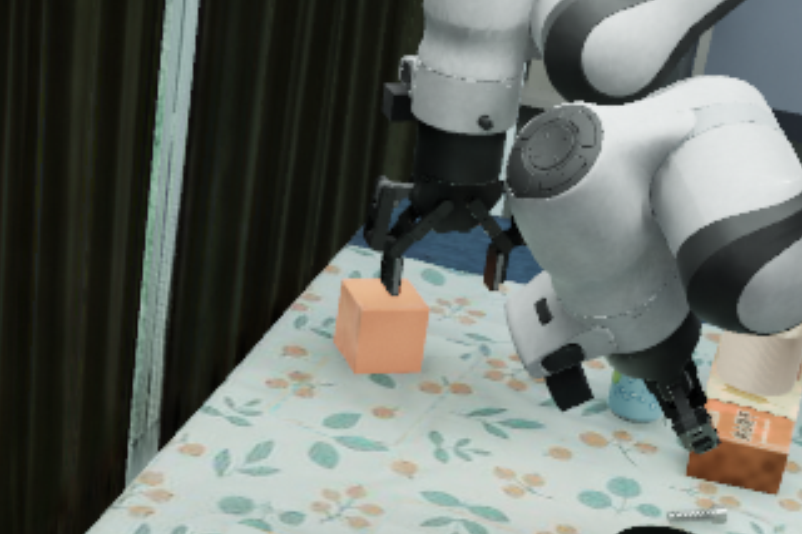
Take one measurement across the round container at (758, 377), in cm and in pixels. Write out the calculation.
Real size ≈ 7.6 cm
Edge pixels: (717, 362), (799, 365)
Size in pixels = √((799 - 717)² + (365 - 362)²) = 82 px
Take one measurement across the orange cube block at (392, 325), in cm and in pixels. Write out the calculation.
Real size ≈ 9.4 cm
Edge pixels: (335, 325), (428, 325)
Size in pixels = 428 - 335 = 93 px
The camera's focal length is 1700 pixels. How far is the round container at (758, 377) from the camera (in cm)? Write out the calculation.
Distance = focal length × real size / size in pixels = 1700 × 7.6 / 82 = 157.6 cm
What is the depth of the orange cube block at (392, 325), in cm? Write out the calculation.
Distance = focal length × real size / size in pixels = 1700 × 9.4 / 93 = 171.8 cm
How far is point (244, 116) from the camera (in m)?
2.09
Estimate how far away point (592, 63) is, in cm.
127.3
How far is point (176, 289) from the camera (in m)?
2.15
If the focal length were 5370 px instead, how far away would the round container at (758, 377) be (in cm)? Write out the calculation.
Distance = focal length × real size / size in pixels = 5370 × 7.6 / 82 = 497.7 cm
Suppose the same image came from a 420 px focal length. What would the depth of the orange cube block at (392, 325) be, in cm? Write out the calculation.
Distance = focal length × real size / size in pixels = 420 × 9.4 / 93 = 42.5 cm
